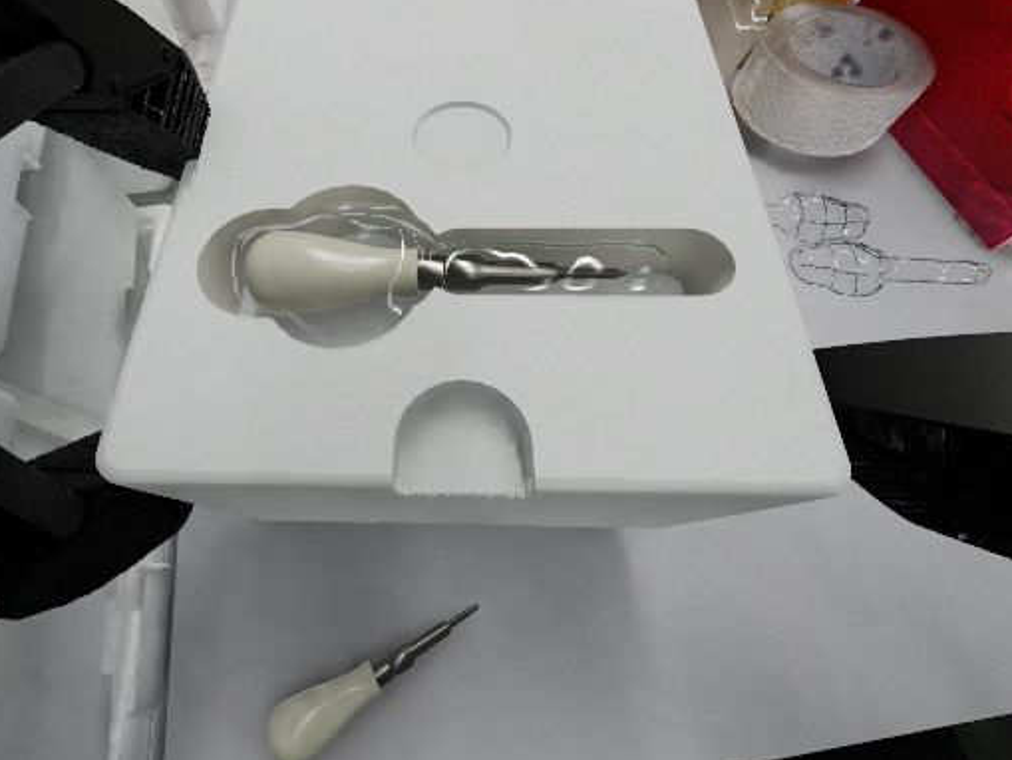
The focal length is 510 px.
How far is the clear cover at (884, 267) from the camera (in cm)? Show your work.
Real size ≈ 11.8 cm
Opposite edges: (791, 267), (989, 267)
Apparent size = 989 - 791 = 198 px
Depth = focal length · real size / apparent size = 510 · 11.8 / 198 = 30.4 cm
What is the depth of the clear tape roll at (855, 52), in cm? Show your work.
Real size ≈ 11.1 cm
Opposite edges: (792, 150), (874, 10)
Apparent size = √((874 - 792)² + (150 - 10)²) = 162 px
Depth = focal length · real size / apparent size = 510 · 11.1 / 162 = 34.9 cm
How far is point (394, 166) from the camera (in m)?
0.147
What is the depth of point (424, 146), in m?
0.152
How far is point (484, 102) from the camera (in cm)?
15.7
